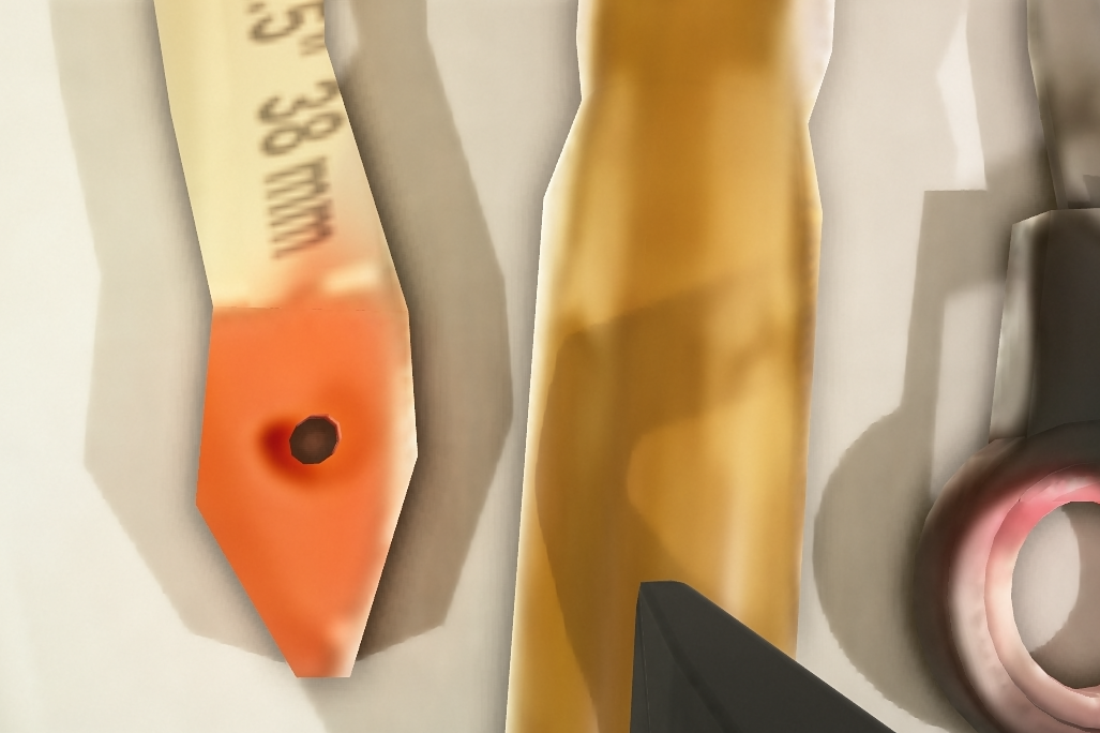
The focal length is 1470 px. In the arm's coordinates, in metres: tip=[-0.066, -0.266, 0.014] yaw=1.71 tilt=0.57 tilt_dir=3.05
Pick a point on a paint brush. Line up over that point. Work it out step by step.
Paint brush: pixel (286, 357)
Where the gripper would land: (297, 621)
Error right in the picture ≈ -0.001 m
Error up in the picture ≈ 0.026 m
Picture right, in the arm's axes = (cos(yaw), sin(yaw)) = (cos(1.71), sin(1.71)) = (-0.139, 0.990)
Picture up, in the arm's axes = (-sin(yaw), cos(yaw)) = (-0.990, -0.139)
Move = error right × picture right + error up × picture up = -0.001 × (-0.139, 0.990) + 0.026 × (-0.990, -0.139) = (-0.026, -0.005) m
New position = tip + move = (-0.066, -0.266) + (-0.026, -0.005) = (-0.092, -0.271) m
Length of the move = √((-0.026)² + (-0.005)²) = 0.026 m
Already lined up (within 0.02 m)? 0.026 ≥ 0.02, so no
